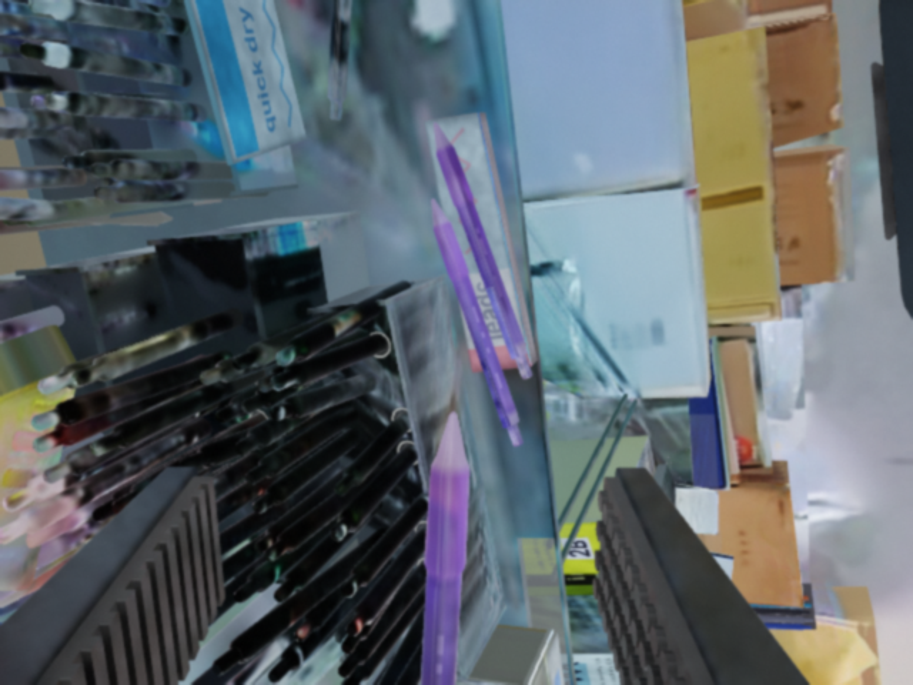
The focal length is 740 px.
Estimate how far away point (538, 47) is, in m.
0.660
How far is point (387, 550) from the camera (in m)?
0.337
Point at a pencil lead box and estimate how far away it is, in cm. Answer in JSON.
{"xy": [484, 190], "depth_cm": 39.3}
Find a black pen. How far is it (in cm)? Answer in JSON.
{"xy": [393, 470], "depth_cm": 35.3}
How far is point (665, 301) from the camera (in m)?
0.681
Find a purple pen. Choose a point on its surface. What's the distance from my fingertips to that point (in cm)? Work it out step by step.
Where the fingertips would meet: at (408, 525), depth: about 12.1 cm
Purple pen: at (458, 199), depth: about 39.0 cm
Forward = object depth - fingertip depth = 39.0 - 12.1 = 26.9 cm
Right of the fingertips: about 0.9 cm
Down from the fingertips: about -10.6 cm
Total distance = sqrt(forward^2 + right^2 + down^2) = sqrt(26.9^2 + 0.9^2 + (-10.6)^2) = 28.9 cm
